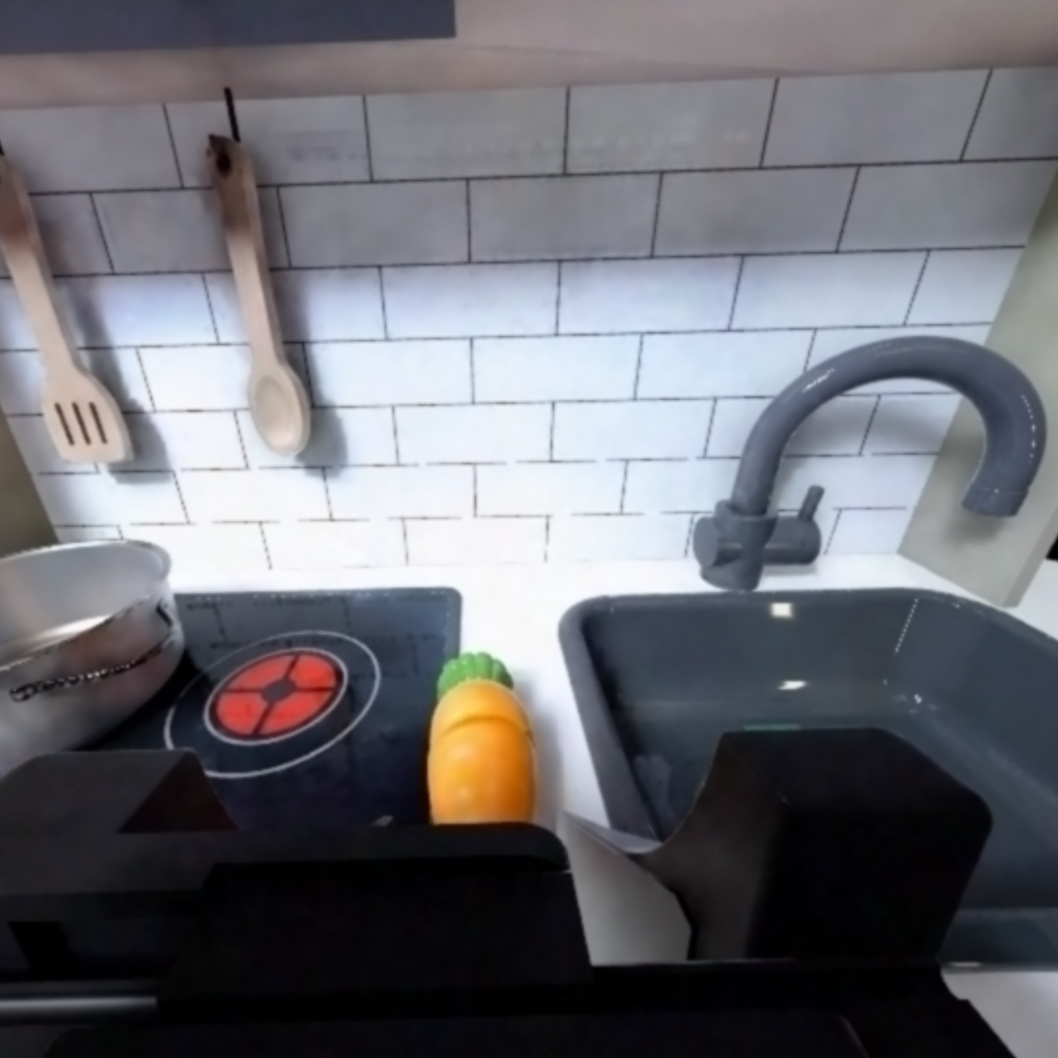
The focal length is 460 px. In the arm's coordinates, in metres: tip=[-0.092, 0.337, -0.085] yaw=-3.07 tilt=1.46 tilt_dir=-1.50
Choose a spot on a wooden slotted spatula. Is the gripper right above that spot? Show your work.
Wooden slotted spatula: at (79, 426)
Going straight down, the gripper lands at: (476, 841)
Error right in the image ≈ -0.224 m
Error up in the image ≈ 0.176 m
Image right, in the arm's axes = (cos(yaw), sin(yaw)) = (cos(-3.07), sin(-3.07)) = (-0.997, -0.072)
Image up, in the arm's axes = (-sin(yaw), cos(yaw)) = (0.072, -0.997)
Move = error right × image right + error up × image up = -0.224 × (-0.997, -0.072) + 0.176 × (0.072, -0.997) = (0.236, -0.159) m
New position = tip + move = (-0.092, 0.337) + (0.236, -0.159) = (0.144, 0.178) m
Length of the move = √(0.236² + (-0.159)²) = 0.285 m
Lined up (within 0.02 m)? 0.285 ≥ 0.02, so no
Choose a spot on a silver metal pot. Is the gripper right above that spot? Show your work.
Silver metal pot: at (4, 695)
Going straight down, the gripper lands at: (476, 841)
Error right in the image ≈ -0.160 m
Error up in the image ≈ 0.028 m
Image right, in the arm's axes = (cos(yaw), sin(yaw)) = (cos(-3.07), sin(-3.07)) = (-0.997, -0.072)
Image up, in the arm's axes = (-sin(yaw), cos(yaw)) = (0.072, -0.997)
Move = error right × image right + error up × image up = -0.160 × (-0.997, -0.072) + 0.028 × (0.072, -0.997) = (0.162, -0.016) m
New position = tip + move = (-0.092, 0.337) + (0.162, -0.016) = (0.070, 0.321) m
Length of the move = √(0.162² + (-0.016)²) = 0.163 m
Lined up (within 0.02 m)? 0.163 ≥ 0.02, so no
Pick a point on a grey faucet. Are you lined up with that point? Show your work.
Grey faucet: at (738, 537)
Going straight down, the gripper lands at: (476, 841)
Error right in the image ≈ 0.157 m
Error up in the image ≈ 0.152 m
Image right, in the arm's axes = (cos(yaw), sin(yaw)) = (cos(-3.07), sin(-3.07)) = (-0.997, -0.072)
Image up, in the arm's axes = (-sin(yaw), cos(yaw)) = (0.072, -0.997)
Move = error right × image right + error up × image up = 0.157 × (-0.997, -0.072) + 0.152 × (0.072, -0.997) = (-0.146, -0.163) m
New position = tip + move = (-0.092, 0.337) + (-0.146, -0.163) = (-0.238, 0.174) m
Length of the move = √((-0.146)² + (-0.163)²) = 0.219 m
Lined up (within 0.02 m)? 0.219 ≥ 0.02, so no
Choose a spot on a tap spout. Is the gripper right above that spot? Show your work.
Tap spout: at (1017, 395)
Going straight down, the gripper lands at: (476, 841)
Error right in the image ≈ 0.254 m
Error up in the image ≈ 0.125 m
Image right, in the arm's axes = (cos(yaw), sin(yaw)) = (cos(-3.07), sin(-3.07)) = (-0.997, -0.072)
Image up, in the arm's axes = (-sin(yaw), cos(yaw)) = (0.072, -0.997)
Move = error right × image right + error up × image up = 0.254 × (-0.997, -0.072) + 0.125 × (0.072, -0.997) = (-0.244, -0.143) m
New position = tip + move = (-0.092, 0.337) + (-0.244, -0.143) = (-0.336, 0.194) m
Length of the move = √((-0.244)² + (-0.143)²) = 0.283 m
Lined up (within 0.02 m)? 0.283 ≥ 0.02, so no
